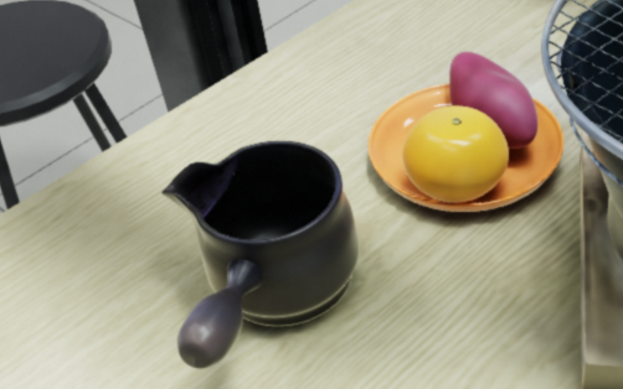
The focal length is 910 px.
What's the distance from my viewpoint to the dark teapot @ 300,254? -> It's 566 millimeters away.
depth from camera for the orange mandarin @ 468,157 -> 630 millimeters or so.
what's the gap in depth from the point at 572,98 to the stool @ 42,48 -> I'd say 971 millimeters.
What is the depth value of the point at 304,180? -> About 644 millimeters.
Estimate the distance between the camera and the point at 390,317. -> Approximately 605 millimeters.
